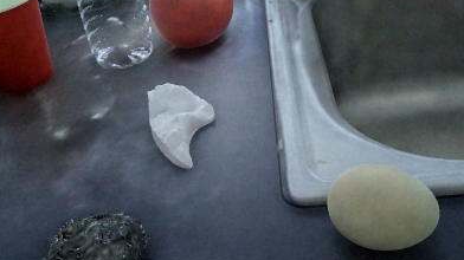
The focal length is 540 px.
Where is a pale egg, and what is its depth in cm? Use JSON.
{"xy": [406, 207], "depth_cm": 25.9}
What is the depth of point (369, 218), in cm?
26.1
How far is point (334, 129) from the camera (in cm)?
37.3
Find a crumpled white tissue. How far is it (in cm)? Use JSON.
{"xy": [169, 105], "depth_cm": 40.4}
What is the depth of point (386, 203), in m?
0.260
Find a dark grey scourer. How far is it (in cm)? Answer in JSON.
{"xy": [88, 252], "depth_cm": 27.6}
